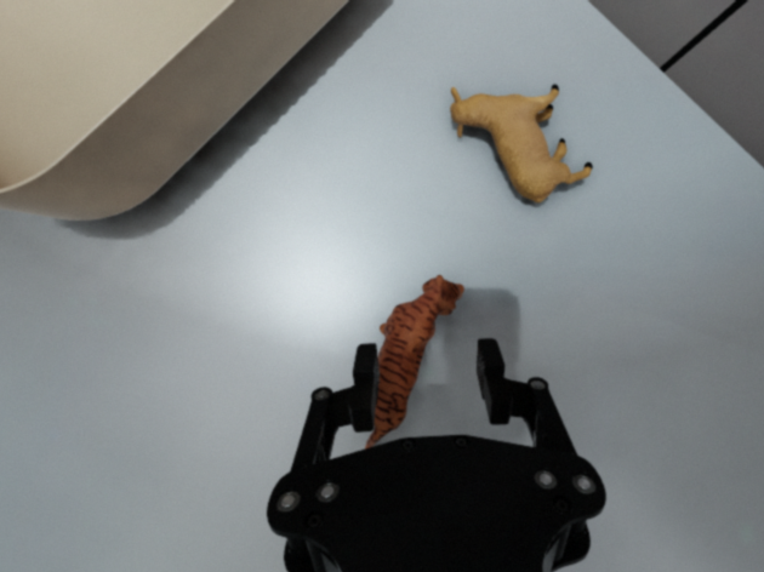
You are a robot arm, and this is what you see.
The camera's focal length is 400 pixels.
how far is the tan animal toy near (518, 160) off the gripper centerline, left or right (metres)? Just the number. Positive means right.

0.060

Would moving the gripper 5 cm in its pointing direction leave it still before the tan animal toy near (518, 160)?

Yep

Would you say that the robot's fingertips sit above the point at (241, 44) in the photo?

Nope

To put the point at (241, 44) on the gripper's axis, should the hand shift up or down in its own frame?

up

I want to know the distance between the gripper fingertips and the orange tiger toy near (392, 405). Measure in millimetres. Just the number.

44

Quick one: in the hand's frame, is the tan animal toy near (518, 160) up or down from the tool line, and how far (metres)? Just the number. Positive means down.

-0.060

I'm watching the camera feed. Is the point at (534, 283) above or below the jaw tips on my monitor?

Above

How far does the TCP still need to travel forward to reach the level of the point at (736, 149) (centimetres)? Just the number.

15.9

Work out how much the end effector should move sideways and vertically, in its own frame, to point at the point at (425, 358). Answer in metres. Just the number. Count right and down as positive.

0.001, 0.053

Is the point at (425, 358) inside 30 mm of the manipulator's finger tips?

Nope

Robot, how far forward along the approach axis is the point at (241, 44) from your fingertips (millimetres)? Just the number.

102

